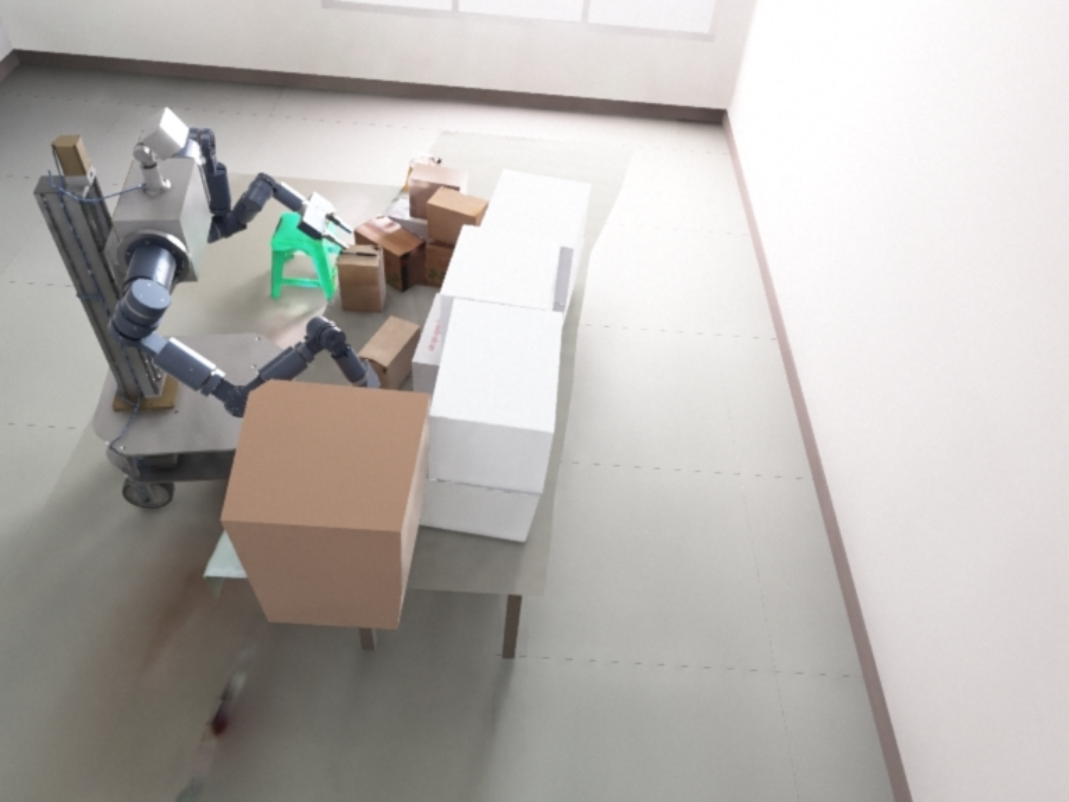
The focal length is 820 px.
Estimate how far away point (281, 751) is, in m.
2.344
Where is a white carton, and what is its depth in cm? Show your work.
Location: (496, 378)
Edge pixels: (483, 485), (507, 304)
Apparent size = √((507 − 483)² + (485 − 304)²) = 183 px
True size ≈ 50.1 cm
Depth = focal length × true size / apparent size = 820 × 50.1 / 183 = 224.5 cm
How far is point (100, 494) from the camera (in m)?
2.885
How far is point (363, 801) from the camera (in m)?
2.270
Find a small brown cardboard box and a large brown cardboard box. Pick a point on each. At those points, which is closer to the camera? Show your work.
Small brown cardboard box: pixel (370, 291), depth ≈ 281.1 cm
Large brown cardboard box: pixel (345, 522), depth ≈ 167.3 cm
Depths: 167.3 < 281.1
Answer: large brown cardboard box
